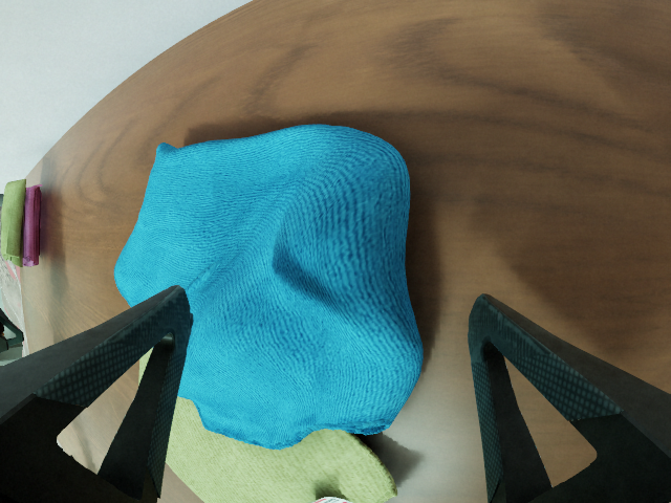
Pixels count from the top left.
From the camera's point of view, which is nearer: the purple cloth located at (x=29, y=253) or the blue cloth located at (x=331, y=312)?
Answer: The blue cloth
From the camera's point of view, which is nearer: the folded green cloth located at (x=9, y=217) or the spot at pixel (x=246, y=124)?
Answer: The spot at pixel (x=246, y=124)
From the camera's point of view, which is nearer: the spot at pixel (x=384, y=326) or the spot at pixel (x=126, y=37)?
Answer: The spot at pixel (x=384, y=326)
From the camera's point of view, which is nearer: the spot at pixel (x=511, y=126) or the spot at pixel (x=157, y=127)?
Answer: The spot at pixel (x=511, y=126)
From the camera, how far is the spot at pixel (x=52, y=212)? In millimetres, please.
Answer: About 400 millimeters
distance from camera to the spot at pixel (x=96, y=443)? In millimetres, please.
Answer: About 365 millimeters
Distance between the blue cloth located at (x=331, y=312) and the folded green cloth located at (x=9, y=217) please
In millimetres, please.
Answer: About 661 millimeters
